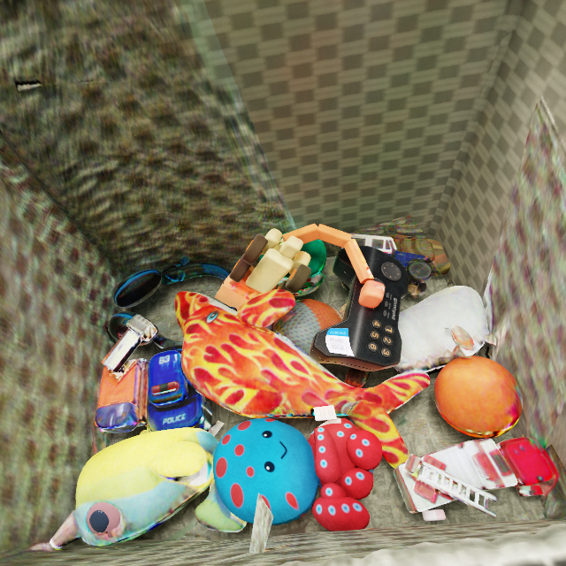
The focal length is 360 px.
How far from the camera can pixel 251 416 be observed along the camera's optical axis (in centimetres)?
33.8

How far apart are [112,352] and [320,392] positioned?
0.745ft

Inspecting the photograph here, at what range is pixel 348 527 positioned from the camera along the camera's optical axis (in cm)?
28.6

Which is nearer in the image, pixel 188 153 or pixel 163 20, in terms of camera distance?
pixel 163 20

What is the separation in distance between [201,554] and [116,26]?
38.9 cm

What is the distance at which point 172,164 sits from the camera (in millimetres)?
389

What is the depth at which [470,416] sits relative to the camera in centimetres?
32.6

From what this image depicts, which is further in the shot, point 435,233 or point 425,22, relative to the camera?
point 435,233

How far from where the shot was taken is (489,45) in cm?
32.5

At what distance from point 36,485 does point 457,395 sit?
384 mm

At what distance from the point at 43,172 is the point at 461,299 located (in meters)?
0.466

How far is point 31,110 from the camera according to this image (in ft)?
1.092

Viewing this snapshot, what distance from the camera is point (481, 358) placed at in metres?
0.352

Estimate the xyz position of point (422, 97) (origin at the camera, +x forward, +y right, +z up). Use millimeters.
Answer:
(358, 138, 184)

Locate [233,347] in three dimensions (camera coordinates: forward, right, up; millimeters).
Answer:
(354, -48, -63)

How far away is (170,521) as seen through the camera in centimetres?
36.6

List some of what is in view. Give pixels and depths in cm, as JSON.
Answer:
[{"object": "toy fire engine", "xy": [421, 482], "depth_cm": 31.2}, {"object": "yellow plush toy", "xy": [150, 489], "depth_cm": 31.2}, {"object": "orange plush toy", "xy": [235, 370], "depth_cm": 33.9}, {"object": "orange ball", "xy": [478, 384], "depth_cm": 32.7}, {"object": "orange toy vehicle", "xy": [129, 402], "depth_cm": 37.6}]

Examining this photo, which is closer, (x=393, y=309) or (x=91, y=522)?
(x=91, y=522)
